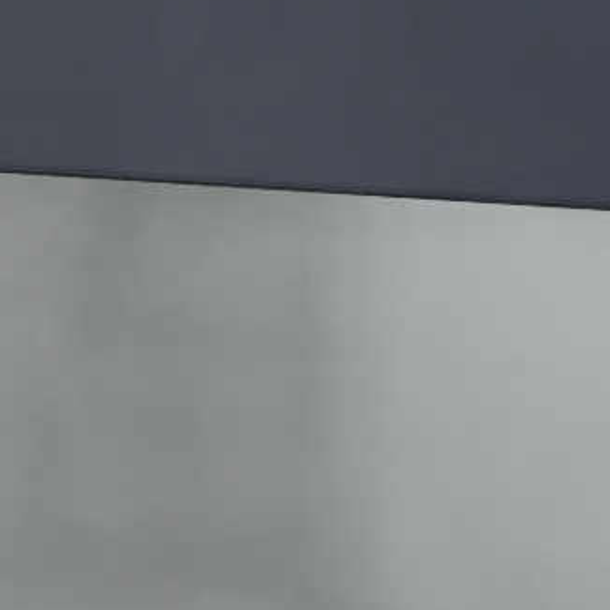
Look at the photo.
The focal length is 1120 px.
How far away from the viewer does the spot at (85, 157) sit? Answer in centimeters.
Approximately 7.5cm.

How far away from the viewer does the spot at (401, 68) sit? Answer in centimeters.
Approximately 7.8cm.

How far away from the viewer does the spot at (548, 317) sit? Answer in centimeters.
Approximately 15.8cm.

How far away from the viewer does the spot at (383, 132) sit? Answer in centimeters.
Approximately 7.7cm.

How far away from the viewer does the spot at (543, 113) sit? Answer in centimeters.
Approximately 7.8cm.

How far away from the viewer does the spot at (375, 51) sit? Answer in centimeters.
Approximately 7.8cm.

